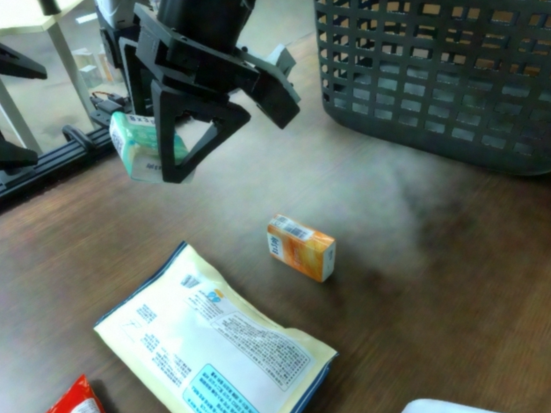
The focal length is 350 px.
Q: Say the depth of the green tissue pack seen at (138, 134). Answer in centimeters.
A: 28.2 cm.
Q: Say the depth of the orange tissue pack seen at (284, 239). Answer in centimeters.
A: 36.7 cm.
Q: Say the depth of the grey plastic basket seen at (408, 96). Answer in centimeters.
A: 48.5 cm.
